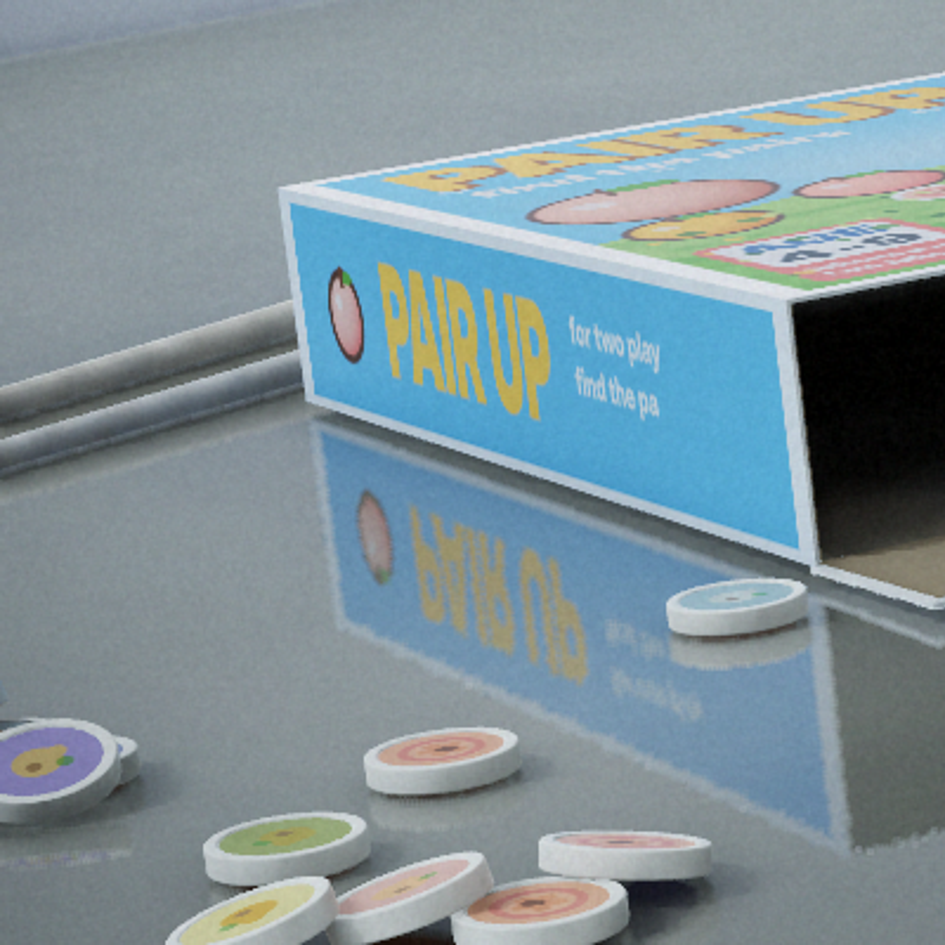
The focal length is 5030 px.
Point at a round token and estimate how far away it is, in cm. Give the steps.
Location: (235, 854)
Edge pixels: (205, 861), (368, 835)
Apparent span = √((368 - 205)² + (861 - 835)²) = 165 px
Physical span ≈ 1.7 cm
Distance from the camera = focal length · physical span / apparent span = 5030 · 1.7 / 165 = 51.8 cm
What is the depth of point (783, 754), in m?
0.55
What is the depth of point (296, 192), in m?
0.78
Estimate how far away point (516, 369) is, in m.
0.71
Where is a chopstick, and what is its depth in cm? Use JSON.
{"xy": [256, 331], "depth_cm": 85.4}
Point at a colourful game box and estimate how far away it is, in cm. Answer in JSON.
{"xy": [731, 334], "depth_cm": 63.8}
